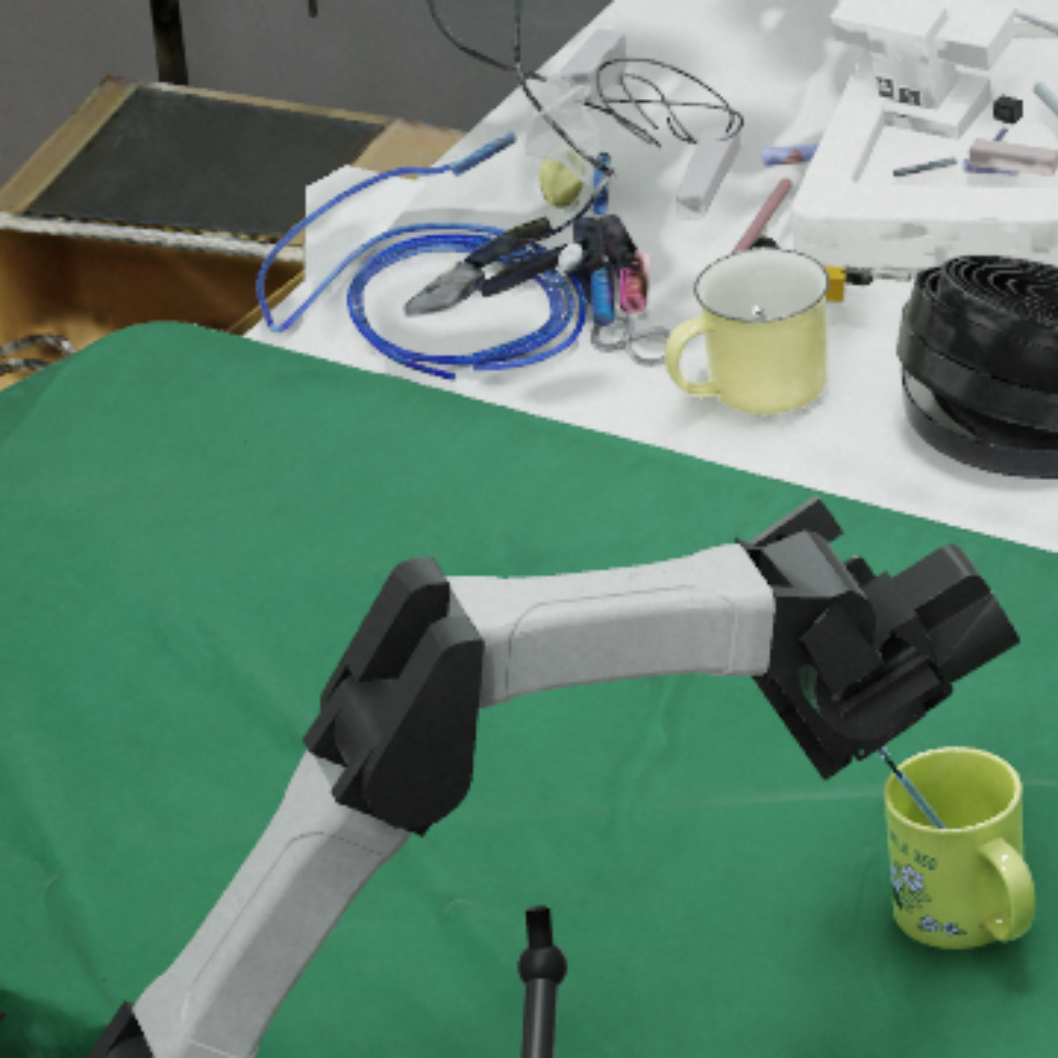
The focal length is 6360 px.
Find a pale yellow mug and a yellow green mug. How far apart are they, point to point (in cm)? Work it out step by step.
Pale yellow mug: at (794, 354), depth ≈ 449.6 cm
Yellow green mug: at (988, 897), depth ≈ 395.1 cm
Offset across the image ≈ 36.8 cm
Depth offset = 449.6 − 395.1 = 54.5 cm
Total distance = √(offset across the image² + depth offset²) = √(36.8² + 54.5²) = 65.8 cm
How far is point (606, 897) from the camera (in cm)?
404.3
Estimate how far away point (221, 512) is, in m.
4.43
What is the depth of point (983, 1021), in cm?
391.2
